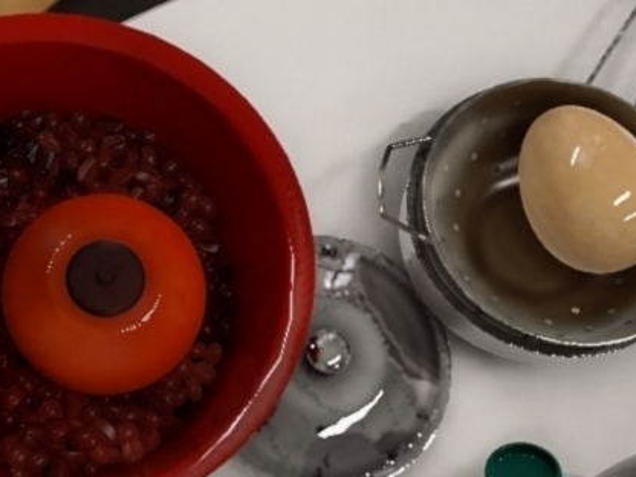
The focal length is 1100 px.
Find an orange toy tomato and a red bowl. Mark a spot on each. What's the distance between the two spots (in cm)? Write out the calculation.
Orange toy tomato: at (116, 288), depth ≈ 32.6 cm
Red bowl: at (271, 242), depth ≈ 35.1 cm
Gap in the image plane ≈ 5.0 cm
Depth gap = 35.1 − 32.6 = 2.5 cm
Total distance = √(gap in the image plane² + depth gap²) = √(5.0² + 2.5²) = 5.6 cm
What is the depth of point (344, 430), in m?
0.373
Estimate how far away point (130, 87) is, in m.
0.366
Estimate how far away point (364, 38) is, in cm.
42.4
